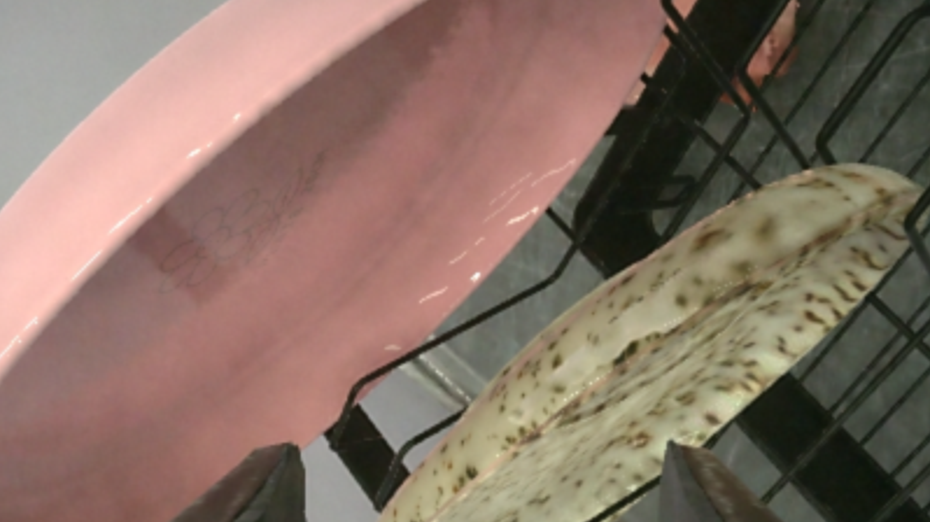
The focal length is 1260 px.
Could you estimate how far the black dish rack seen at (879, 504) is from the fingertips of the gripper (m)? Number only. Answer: 0.375
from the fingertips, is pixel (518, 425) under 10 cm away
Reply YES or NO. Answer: YES.
